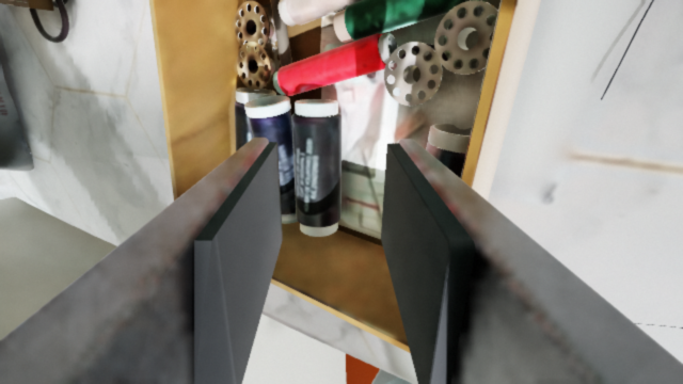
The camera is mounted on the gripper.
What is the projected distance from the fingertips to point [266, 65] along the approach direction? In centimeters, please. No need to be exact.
8 centimeters.
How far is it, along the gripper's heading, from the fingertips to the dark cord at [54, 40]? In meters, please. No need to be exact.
0.19 meters.
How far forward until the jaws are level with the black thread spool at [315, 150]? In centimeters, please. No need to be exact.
5 centimeters.
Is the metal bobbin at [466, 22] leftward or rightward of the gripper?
Right.
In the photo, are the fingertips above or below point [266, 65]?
Below.
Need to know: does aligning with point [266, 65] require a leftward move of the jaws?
Yep.
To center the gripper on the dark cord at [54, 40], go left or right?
Left.
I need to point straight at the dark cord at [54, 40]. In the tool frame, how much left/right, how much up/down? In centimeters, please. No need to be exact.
Left 20 centimeters / up 5 centimeters.
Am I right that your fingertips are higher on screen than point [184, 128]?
Nope.
